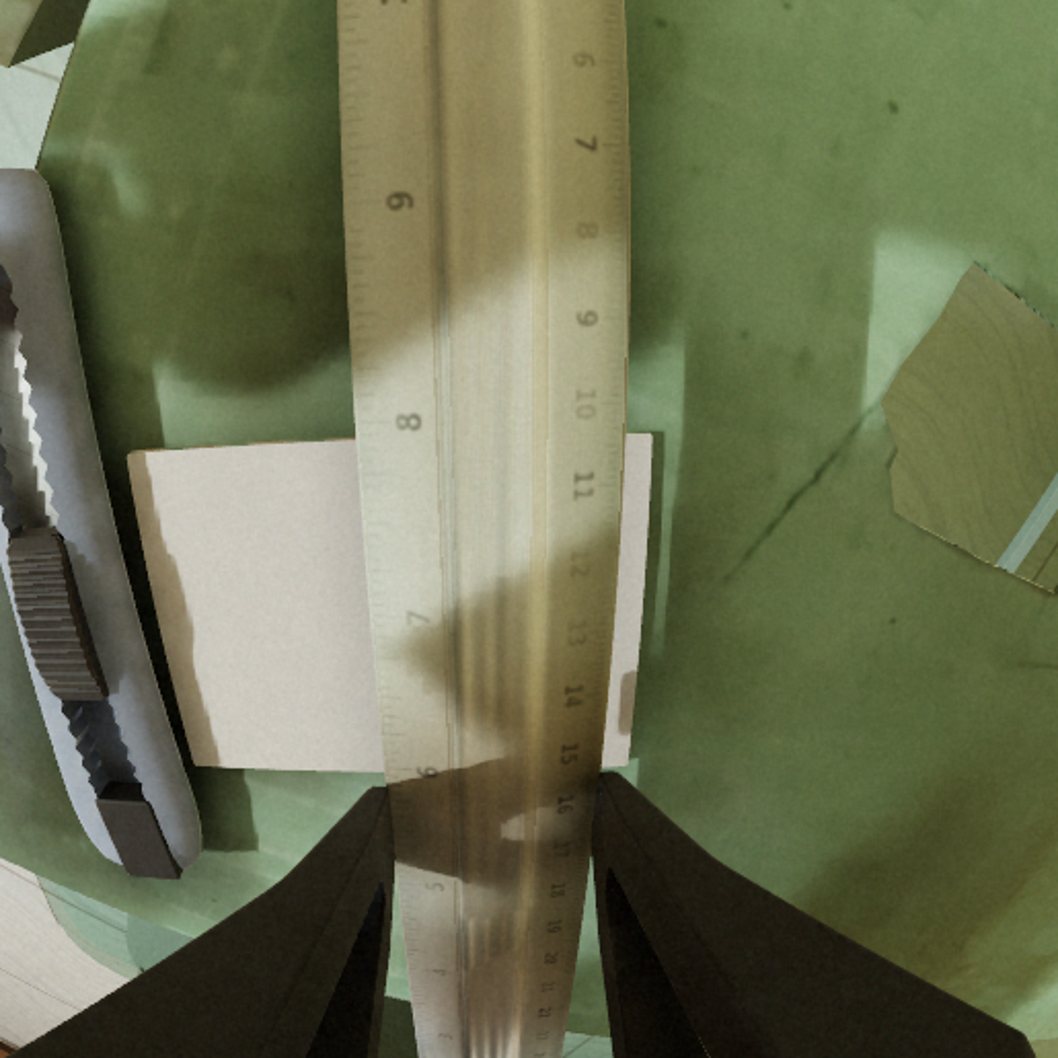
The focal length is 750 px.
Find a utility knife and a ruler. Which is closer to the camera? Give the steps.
Utility knife: pixel (85, 648), depth ~ 12.1 cm
Ruler: pixel (494, 730), depth ~ 10.0 cm
Compare the depths: 10.0 < 12.1
Closer to the camera: ruler
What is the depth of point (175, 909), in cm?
16.6
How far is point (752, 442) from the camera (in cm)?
11.7
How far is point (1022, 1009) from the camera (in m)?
0.193
